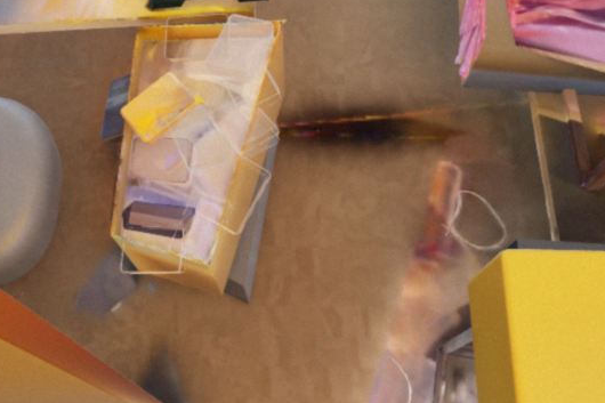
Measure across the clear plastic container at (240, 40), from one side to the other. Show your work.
True span ≈ 11.7 cm
Edge pixels: (218, 36), (262, 58)
Span in pixels = √((262 − 218)² + (58 − 36)²) = 49 px
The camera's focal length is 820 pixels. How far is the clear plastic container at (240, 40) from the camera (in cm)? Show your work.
Depth = focal length × true span / span in pixels = 820 × 11.7 / 49 = 195.8 cm
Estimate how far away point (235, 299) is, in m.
2.416
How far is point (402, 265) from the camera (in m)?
2.427
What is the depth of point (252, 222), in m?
2.237
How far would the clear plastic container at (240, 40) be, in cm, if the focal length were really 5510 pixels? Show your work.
Depth = focal length × true span / span in pixels = 5510 × 11.7 / 49 = 1315.7 cm
